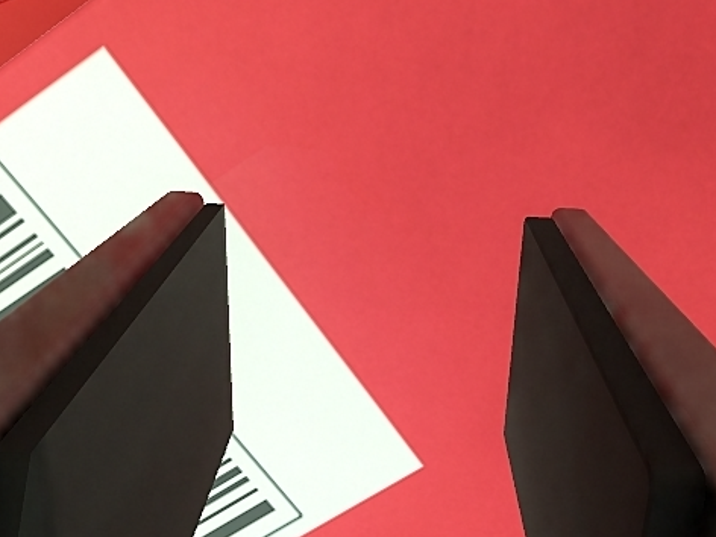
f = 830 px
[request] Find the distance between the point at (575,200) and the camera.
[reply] 16.6 centimetres.
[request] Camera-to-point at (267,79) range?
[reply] 16.1 centimetres.
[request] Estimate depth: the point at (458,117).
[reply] 16.2 centimetres.
